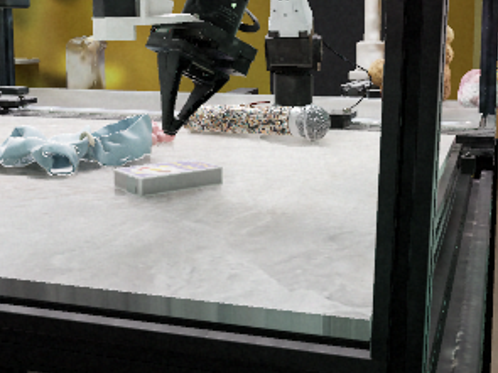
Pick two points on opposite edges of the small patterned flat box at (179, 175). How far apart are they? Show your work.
Actual size ≈ 10.2 cm
Edge pixels: (115, 184), (222, 170)
Size in the image = √((222 − 115)² + (184 − 170)²) = 108 px
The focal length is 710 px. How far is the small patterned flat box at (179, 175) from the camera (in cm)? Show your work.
Distance = focal length × actual size / size in the image = 710 × 10.2 / 108 = 67.1 cm
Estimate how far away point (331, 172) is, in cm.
75.5
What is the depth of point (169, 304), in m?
0.402
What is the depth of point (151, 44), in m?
0.689
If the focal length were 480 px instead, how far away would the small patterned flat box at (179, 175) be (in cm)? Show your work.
Distance = focal length × actual size / size in the image = 480 × 10.2 / 108 = 45.3 cm
